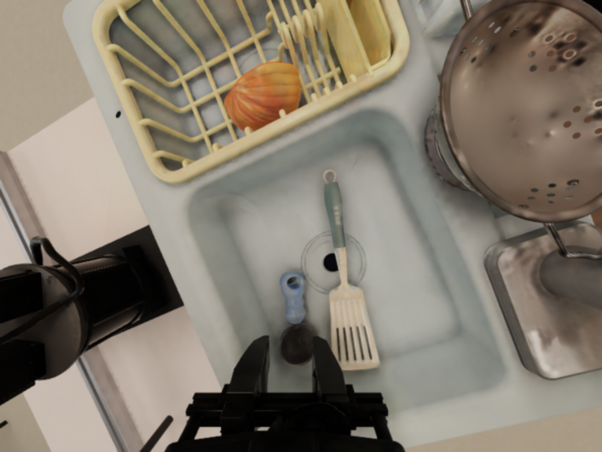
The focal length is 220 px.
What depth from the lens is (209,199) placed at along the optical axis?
18.5cm

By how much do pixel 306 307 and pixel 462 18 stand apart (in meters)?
0.23

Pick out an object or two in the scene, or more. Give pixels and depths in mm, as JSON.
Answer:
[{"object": "blue handled scoop", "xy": [298, 354], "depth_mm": 214}, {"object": "metal colander", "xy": [492, 106], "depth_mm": 127}, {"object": "yellow dish rack", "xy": [364, 71], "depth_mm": 134}, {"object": "spatula", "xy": [343, 298], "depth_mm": 211}]

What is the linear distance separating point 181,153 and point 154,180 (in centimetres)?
4.1

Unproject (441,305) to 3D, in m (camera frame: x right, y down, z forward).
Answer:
(0.129, 0.073, 0.201)

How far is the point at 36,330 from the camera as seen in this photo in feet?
0.62

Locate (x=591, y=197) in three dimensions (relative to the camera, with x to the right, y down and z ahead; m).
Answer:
(0.131, -0.013, 0.099)

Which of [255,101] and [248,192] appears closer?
[255,101]

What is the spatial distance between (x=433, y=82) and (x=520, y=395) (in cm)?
20.4

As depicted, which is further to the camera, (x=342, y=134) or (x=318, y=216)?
(x=318, y=216)

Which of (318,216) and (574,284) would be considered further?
(318,216)

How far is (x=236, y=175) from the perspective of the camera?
0.17 meters

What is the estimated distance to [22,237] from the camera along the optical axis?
0.32 meters

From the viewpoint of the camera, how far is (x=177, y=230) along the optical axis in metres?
0.16

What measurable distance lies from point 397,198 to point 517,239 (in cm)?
8.6

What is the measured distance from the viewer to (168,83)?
0.20m

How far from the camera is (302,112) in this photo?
0.14 meters

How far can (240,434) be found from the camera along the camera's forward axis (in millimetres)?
93
